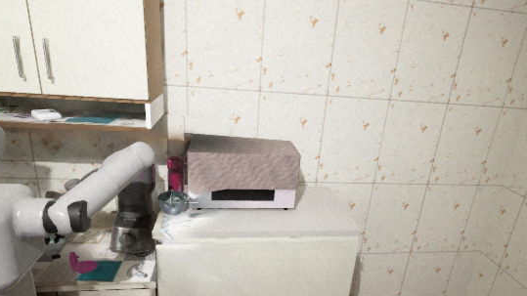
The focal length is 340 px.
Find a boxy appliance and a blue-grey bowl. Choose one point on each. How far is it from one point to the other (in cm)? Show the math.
Boxy appliance: at (262, 162), depth: about 135.8 cm
Blue-grey bowl: at (176, 209), depth: about 133.5 cm
Gap in the image plane: about 38.5 cm
Depth gap = 135.8 - 133.5 = 2.3 cm
Distance = sqrt(gap in the image plane^2 + depth gap^2) = sqrt(38.5^2 + 2.3^2) = 38.6 cm
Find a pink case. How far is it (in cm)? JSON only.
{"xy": [90, 267], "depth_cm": 135.3}
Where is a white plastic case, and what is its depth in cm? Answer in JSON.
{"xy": [43, 115], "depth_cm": 120.5}
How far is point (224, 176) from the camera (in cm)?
135.4
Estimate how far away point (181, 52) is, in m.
1.46
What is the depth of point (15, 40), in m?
1.05
